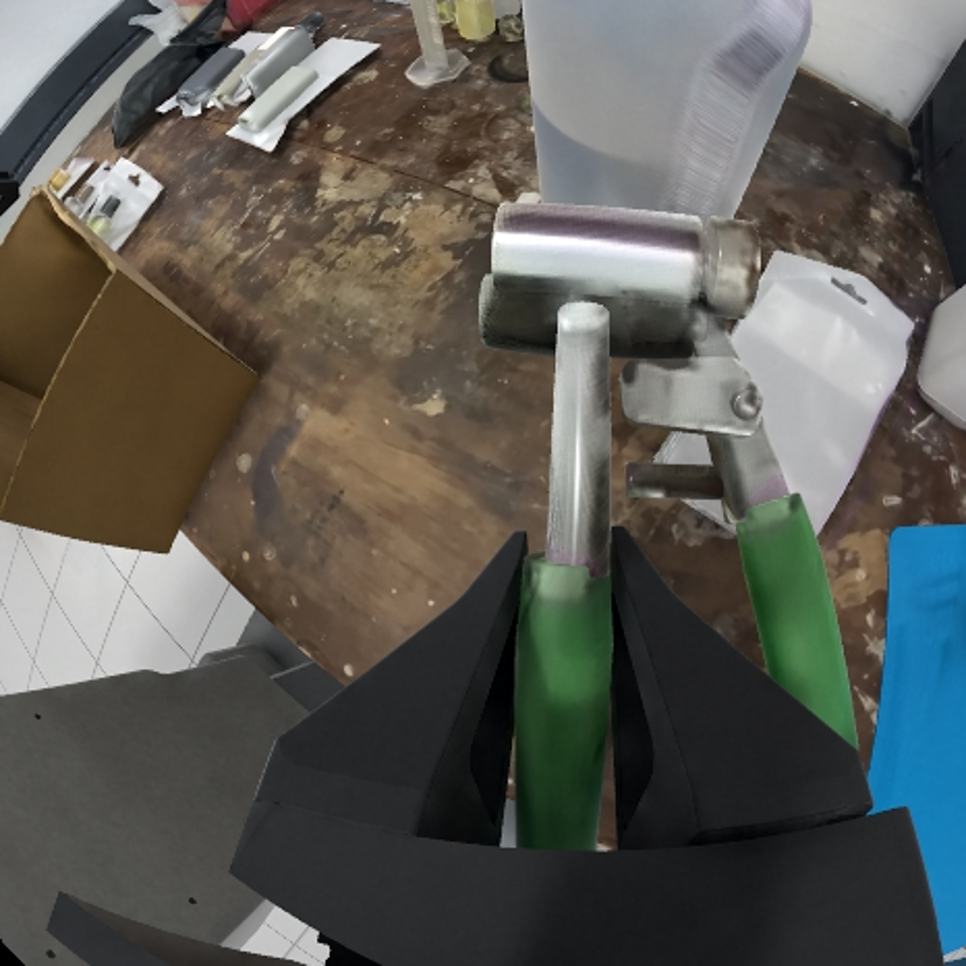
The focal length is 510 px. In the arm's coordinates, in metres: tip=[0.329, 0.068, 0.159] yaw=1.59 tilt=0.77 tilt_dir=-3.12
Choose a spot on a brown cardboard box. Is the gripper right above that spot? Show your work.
Brown cardboard box: pixel (48, 409)
Where the gripper would land: (570, 549)
Offset right in the picture ≈ -0.220 m
Offset up in the picture ≈ 0.039 m
Picture right, in the arm's axes = (cos(yaw), sin(yaw)) = (cos(1.59), sin(1.59)) = (-0.019, 1.000)
Picture up, in the arm's axes = (-sin(yaw), cos(yaw)) = (-1.000, -0.019)
Move = offset right * picture right + offset up * picture up = -0.220 * (-0.019, 1.000) + 0.039 * (-1.000, -0.019) = (-0.035, -0.221) m
Target = tip + move = (0.329, 0.068) + (-0.035, -0.221) = (0.294, -0.153) m
Distance to move = sqrt((-0.035)^2 + (-0.221)^2) = 0.224 m
Lined up (within 0.02 m)? 0.224 >= 0.02, so no
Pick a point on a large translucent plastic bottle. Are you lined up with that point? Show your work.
Large translucent plastic bottle: pixel (658, 73)
Where the gripper would land: (570, 549)
Offset right in the picture ≈ 0.019 m
Offset up in the picture ≈ 0.102 m
Picture right, in the arm's axes = (cos(yaw), sin(yaw)) = (cos(1.59), sin(1.59)) = (-0.019, 1.000)
Picture up, in the arm's axes = (-sin(yaw), cos(yaw)) = (-1.000, -0.019)
Move = offset right * picture right + offset up * picture up = 0.019 * (-0.019, 1.000) + 0.102 * (-1.000, -0.019) = (-0.102, 0.017) m
Target = tip + move = (0.329, 0.068) + (-0.102, 0.017) = (0.227, 0.085) m
Distance to move = sqrt((-0.102)^2 + 0.017^2) = 0.103 m
Lined up (within 0.02 m)? 0.103 >= 0.02, so no
